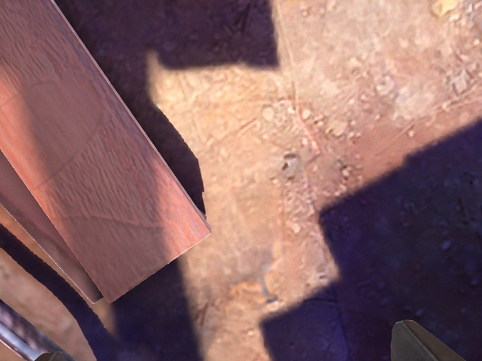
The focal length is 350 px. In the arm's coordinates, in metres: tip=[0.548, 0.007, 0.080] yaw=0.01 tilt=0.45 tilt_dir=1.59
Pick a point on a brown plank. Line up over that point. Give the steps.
Brown plank: pixel (121, 172)
Where the gripper would land: (226, 245)
Offset right in the image ≈ -0.051 m
Offset up in the image ≈ 0.049 m
Image right, in the arm's axes = (cos(yaw), sin(yaw)) = (cos(0.01), sin(0.01)) = (1.000, 0.010)
Image up, in the arm's axes = (-sin(yaw), cos(yaw)) = (-0.010, 1.000)
Move = offset right × image right + offset up × image up = -0.051 × (1.000, 0.010) + 0.049 × (-0.010, 1.000) = (-0.051, 0.048) m
New position = tip + move = (0.548, 0.007) + (-0.051, 0.048) = (0.497, 0.055) m
Distance to move = √((-0.051)² + 0.048²) = 0.070 m
Lined up already (within 0.02 m)? 0.070 ≥ 0.02, so no
